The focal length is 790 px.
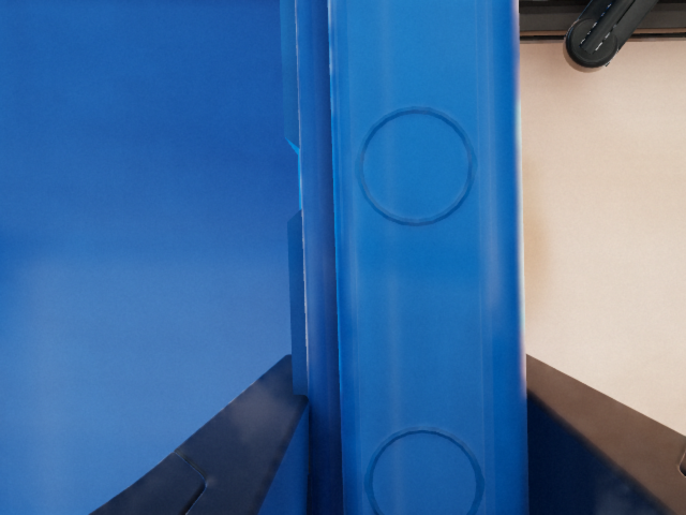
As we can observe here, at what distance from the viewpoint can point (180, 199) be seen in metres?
0.284

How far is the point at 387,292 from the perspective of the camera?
7.5 centimetres

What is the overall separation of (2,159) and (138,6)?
75 mm

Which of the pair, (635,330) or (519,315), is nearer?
(519,315)

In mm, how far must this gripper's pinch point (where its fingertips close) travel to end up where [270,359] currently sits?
175

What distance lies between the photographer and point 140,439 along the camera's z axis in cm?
29.0

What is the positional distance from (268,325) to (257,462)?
211 mm

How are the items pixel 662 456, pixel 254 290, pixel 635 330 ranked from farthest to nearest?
pixel 635 330
pixel 254 290
pixel 662 456

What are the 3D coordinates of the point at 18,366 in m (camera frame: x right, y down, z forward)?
(-0.120, 0.040, 0.294)

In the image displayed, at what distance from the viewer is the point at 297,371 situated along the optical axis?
9.1 cm

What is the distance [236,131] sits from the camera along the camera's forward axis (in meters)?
0.280

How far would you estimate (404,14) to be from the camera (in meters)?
0.074

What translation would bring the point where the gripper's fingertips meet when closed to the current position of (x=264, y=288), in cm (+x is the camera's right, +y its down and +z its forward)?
(-3.5, -0.8, 17.0)

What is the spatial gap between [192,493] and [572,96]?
314mm

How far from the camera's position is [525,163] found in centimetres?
34.7

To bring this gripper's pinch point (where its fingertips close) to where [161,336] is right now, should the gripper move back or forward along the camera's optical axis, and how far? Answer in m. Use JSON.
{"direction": "forward", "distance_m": 0.176}

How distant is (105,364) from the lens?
0.290m

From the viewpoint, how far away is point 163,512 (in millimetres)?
63

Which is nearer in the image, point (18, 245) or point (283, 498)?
point (283, 498)

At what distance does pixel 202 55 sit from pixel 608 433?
23.3 cm

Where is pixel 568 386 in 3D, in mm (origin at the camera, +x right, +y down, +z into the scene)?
(26, 15, 92)

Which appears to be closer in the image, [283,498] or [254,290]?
[283,498]

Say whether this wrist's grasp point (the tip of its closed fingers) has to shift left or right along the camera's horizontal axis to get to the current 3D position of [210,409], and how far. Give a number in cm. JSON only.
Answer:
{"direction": "left", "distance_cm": 5.4}

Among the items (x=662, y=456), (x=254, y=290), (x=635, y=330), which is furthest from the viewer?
(x=635, y=330)

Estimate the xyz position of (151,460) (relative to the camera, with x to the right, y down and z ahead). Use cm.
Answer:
(-7.0, 7.4, 29.0)

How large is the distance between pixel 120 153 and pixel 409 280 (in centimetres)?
23.1

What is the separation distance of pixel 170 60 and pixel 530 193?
16.3 centimetres
